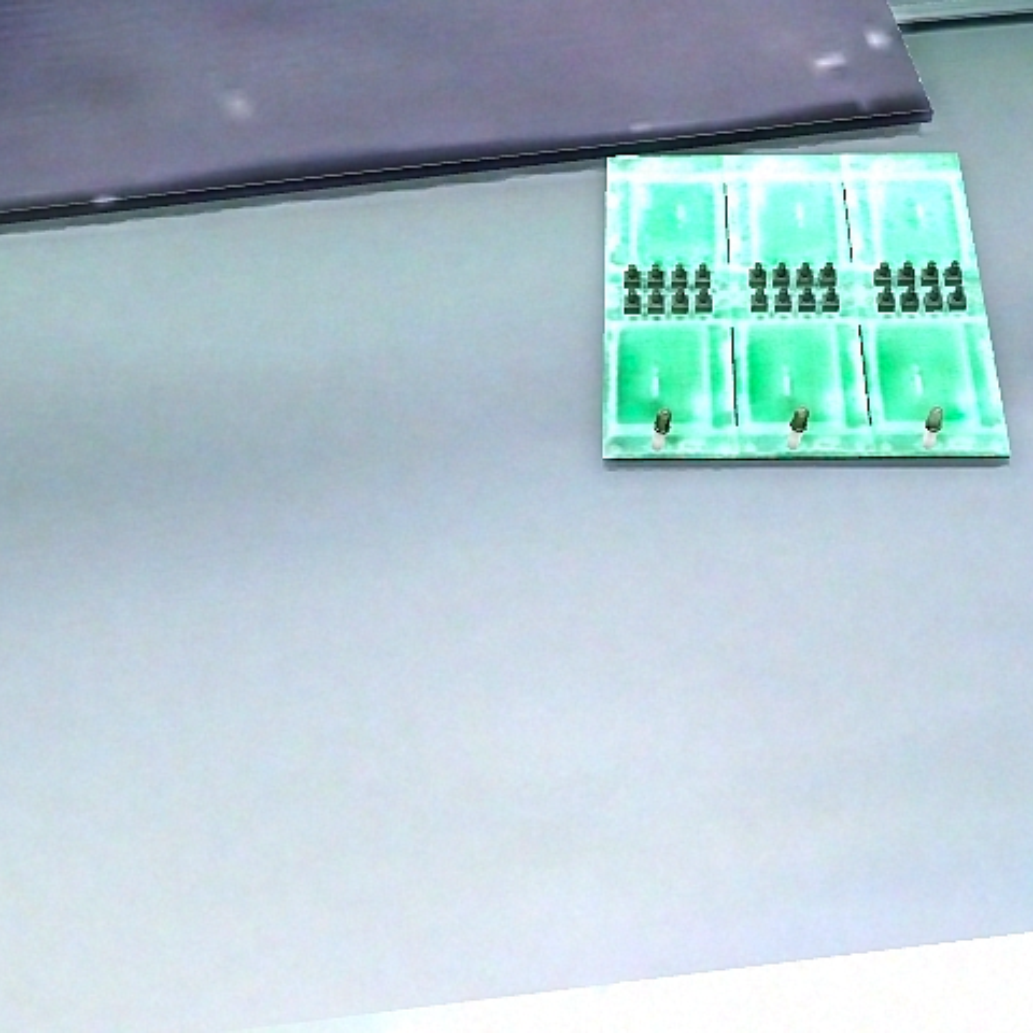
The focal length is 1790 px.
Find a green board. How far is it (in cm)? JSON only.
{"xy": [780, 216], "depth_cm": 67.5}
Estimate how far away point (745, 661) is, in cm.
55.3
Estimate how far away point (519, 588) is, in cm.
57.2
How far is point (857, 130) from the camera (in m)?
0.716
